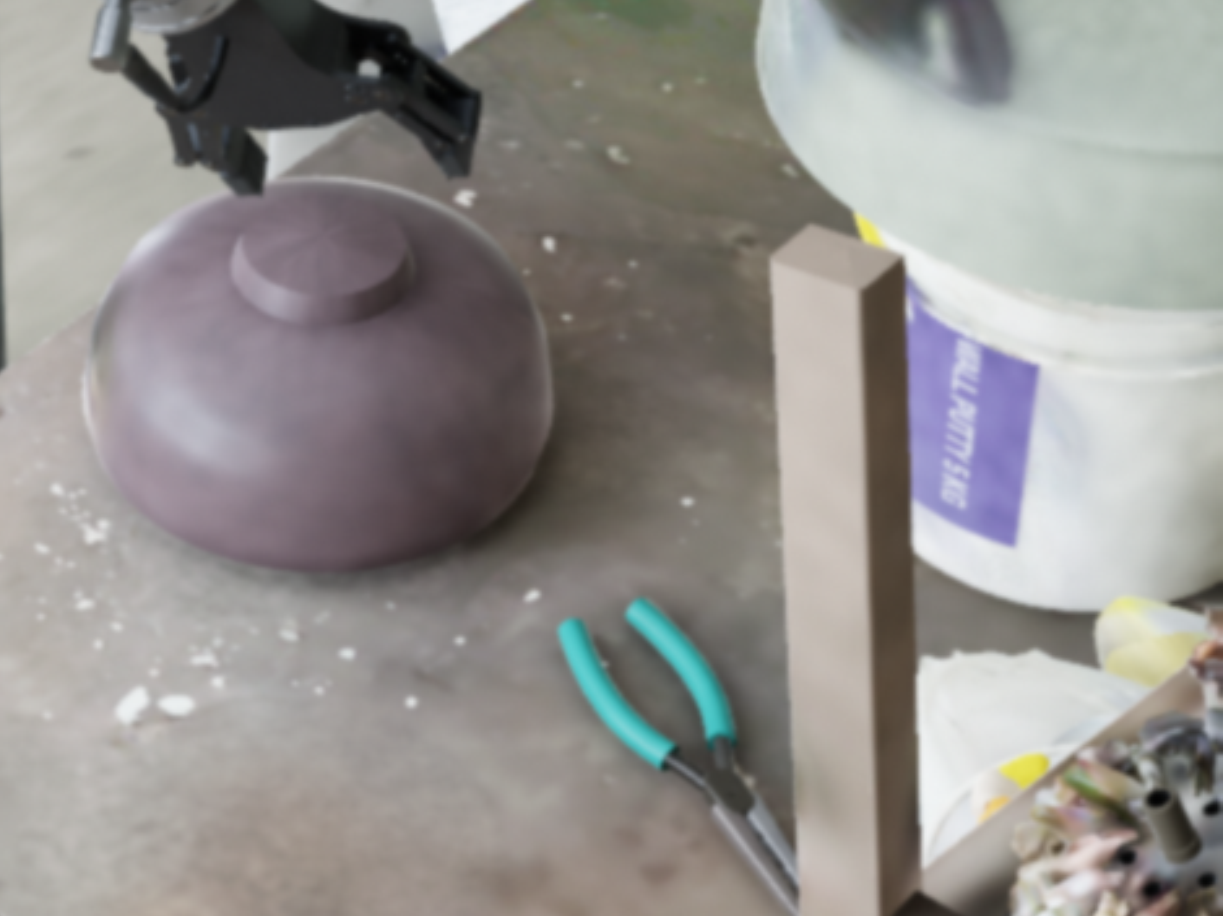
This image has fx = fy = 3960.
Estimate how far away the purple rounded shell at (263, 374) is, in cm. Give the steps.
Physical size ~ 18.1 cm
Endpoints: (86, 374), (549, 374)
Apparent size = 549 - 86 = 463 px
Distance = focal length * physical size / apparent size = 3960 * 18.1 / 463 = 154.8 cm
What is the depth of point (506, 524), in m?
1.56
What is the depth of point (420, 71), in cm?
134.2
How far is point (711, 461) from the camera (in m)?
1.59
